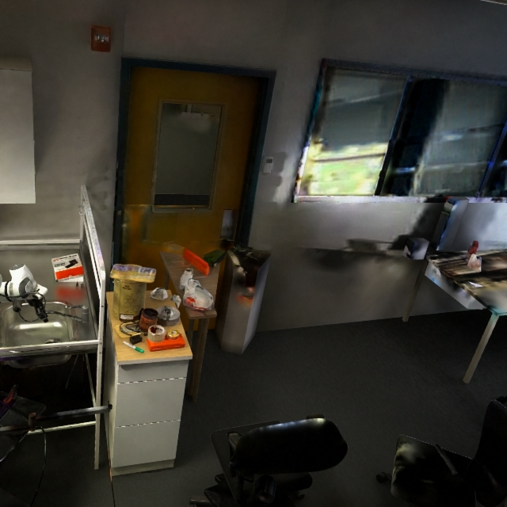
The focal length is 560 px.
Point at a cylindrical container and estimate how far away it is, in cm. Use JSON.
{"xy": [123, 310], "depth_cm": 310.9}
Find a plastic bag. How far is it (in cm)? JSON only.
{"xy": [193, 297], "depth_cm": 347.3}
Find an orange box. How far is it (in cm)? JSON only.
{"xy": [205, 267], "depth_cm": 384.9}
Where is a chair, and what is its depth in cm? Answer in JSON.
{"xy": [267, 449], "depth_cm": 261.1}
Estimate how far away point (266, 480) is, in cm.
279.5
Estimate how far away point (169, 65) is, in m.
3.44
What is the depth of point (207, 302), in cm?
347.2
